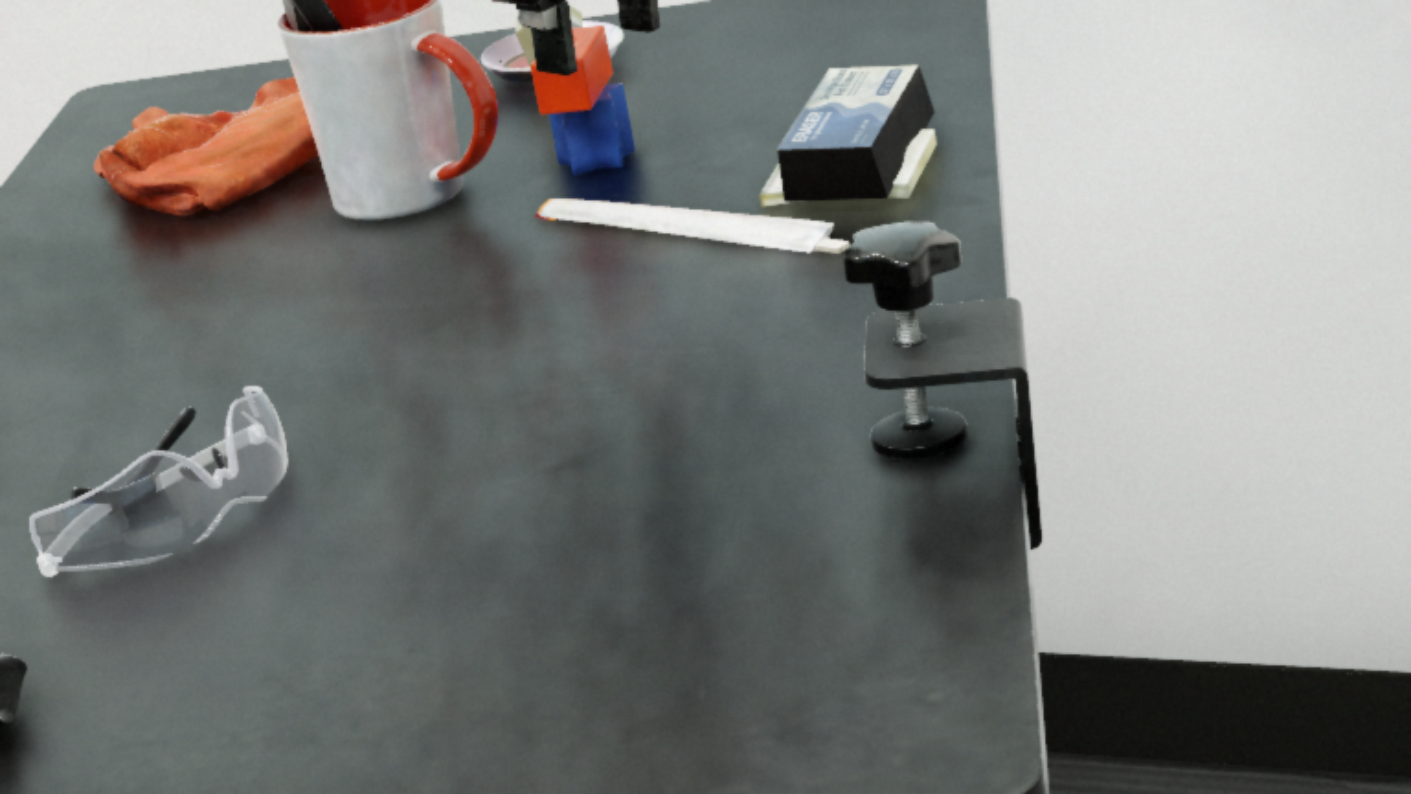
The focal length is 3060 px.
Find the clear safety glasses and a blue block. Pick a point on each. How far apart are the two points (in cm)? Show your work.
Clear safety glasses: pixel (155, 504), depth ≈ 131.2 cm
Blue block: pixel (575, 138), depth ≈ 168.3 cm
Difference in the image plane ≈ 25.0 cm
Depth difference = 168.3 - 131.2 = 37.1 cm
Distance = √(difference in the image plane² + depth difference²) = √(25.0² + 37.1²) = 44.7 cm
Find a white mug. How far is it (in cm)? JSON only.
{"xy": [395, 46], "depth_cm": 163.0}
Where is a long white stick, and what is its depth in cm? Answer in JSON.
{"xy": [761, 236], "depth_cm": 154.5}
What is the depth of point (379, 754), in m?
1.132
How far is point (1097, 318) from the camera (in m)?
2.405
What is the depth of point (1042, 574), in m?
2.534
